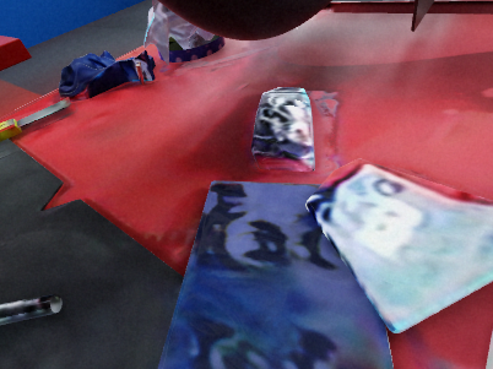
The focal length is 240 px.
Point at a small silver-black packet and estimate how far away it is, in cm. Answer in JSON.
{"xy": [286, 145], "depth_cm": 21.7}
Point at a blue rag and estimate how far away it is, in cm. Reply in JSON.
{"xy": [80, 71], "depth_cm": 36.7}
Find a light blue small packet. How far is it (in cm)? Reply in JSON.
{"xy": [390, 211], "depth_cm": 15.5}
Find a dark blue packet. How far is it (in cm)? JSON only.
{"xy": [249, 359], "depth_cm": 11.9}
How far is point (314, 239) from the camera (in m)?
0.156
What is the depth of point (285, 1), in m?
0.246
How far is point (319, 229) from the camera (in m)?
0.161
